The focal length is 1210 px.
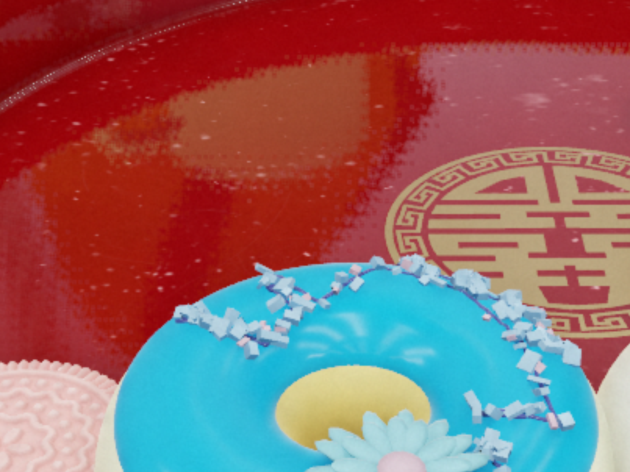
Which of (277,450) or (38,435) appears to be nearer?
(277,450)

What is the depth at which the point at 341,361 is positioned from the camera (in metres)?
0.166

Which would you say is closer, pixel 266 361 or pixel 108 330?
pixel 266 361

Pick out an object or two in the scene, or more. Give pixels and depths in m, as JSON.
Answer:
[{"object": "blue donut", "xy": [460, 441], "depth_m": 0.139}]

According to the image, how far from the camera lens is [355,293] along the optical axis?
6.69 inches

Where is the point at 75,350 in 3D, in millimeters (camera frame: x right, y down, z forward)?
(-43, 21, 215)

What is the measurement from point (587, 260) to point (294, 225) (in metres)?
0.059

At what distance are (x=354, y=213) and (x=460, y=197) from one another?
2.3 centimetres

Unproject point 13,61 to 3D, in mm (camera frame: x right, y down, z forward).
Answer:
(-75, -43, 303)

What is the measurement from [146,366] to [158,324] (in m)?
0.064

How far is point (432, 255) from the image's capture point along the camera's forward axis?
0.780 feet

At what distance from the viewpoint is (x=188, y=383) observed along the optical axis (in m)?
0.153

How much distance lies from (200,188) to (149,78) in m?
0.059

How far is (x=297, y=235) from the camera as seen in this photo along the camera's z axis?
0.806 ft

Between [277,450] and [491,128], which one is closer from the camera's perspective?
[277,450]

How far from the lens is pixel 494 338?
0.526 feet

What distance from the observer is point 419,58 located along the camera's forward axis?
12.43 inches

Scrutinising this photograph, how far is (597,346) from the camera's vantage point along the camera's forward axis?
21.2 centimetres
